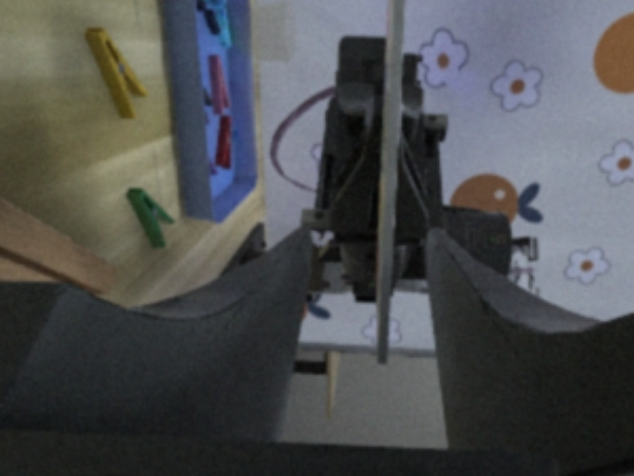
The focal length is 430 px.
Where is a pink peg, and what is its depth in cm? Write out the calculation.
Location: (216, 96)
Edge pixels: (213, 55), (222, 114)
Span in the image = sqrt((222 - 213)^2 + (114 - 55)^2) = 60 px
Physical span ≈ 7.1 cm
Distance from the camera = focal length * physical span / span in the image = 430 * 7.1 / 60 = 50.9 cm
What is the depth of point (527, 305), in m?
0.079
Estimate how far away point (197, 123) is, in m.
0.445
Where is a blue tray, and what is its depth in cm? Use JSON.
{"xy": [199, 191], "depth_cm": 47.1}
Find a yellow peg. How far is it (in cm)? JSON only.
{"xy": [119, 77], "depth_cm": 33.4}
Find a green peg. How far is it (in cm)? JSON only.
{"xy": [148, 214], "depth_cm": 38.7}
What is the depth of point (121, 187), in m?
0.364
